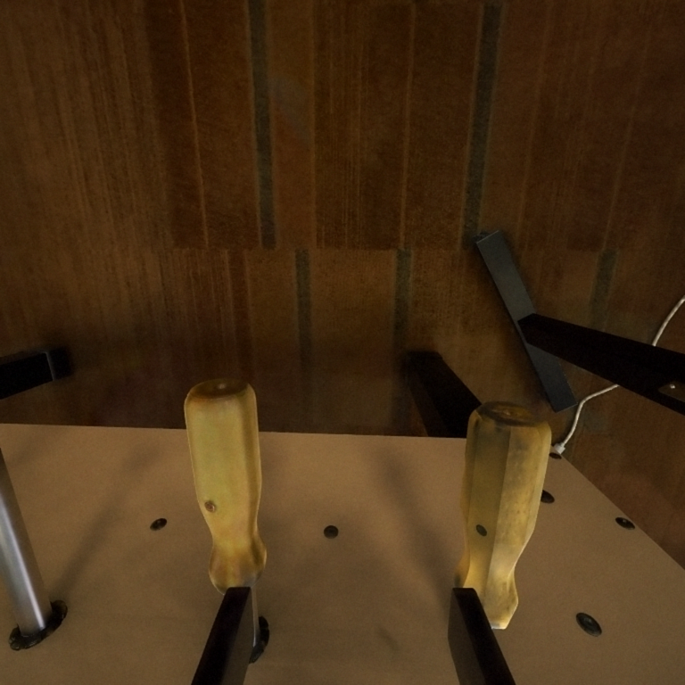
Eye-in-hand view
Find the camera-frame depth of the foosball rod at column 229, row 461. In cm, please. Relative to the camera, the foosball rod at column 229, row 461 sits at a depth of 14.8 centimeters.
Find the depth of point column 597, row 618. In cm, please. Relative to the camera, point column 597, row 618 sits at a depth of 21.2 centimeters.
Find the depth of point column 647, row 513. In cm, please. Relative to the camera, point column 647, row 513 sits at a depth of 107.6 centimeters.
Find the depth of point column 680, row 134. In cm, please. Relative to the camera, point column 680, row 134 sits at a depth of 78.7 centimeters.
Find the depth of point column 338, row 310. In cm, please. Relative to the camera, point column 338, row 310 sits at a depth of 96.0 centimeters.
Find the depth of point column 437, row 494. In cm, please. Relative to the camera, point column 437, row 494 sits at a depth of 32.8 centimeters.
